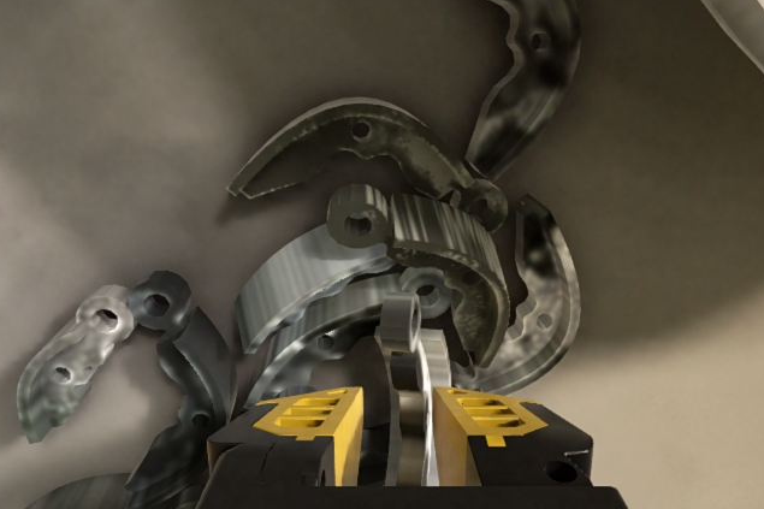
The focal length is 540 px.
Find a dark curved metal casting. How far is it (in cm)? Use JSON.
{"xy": [178, 466], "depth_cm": 18.5}
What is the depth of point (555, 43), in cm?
15.5
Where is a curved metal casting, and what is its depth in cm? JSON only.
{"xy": [46, 390], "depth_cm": 17.2}
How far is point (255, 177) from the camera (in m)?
0.158
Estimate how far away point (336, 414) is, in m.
0.130
